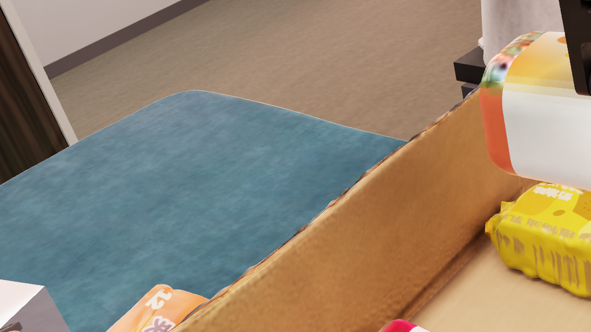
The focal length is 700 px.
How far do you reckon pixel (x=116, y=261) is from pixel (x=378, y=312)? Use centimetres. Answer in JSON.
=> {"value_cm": 30.5}
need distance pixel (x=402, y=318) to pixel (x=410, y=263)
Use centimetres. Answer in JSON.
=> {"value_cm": 4.0}
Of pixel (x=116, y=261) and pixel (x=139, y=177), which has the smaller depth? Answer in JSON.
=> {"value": "pixel (x=116, y=261)"}
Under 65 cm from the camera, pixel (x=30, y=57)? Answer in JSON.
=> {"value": false}
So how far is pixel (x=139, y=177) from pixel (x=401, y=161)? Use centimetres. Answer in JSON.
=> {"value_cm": 43.4}
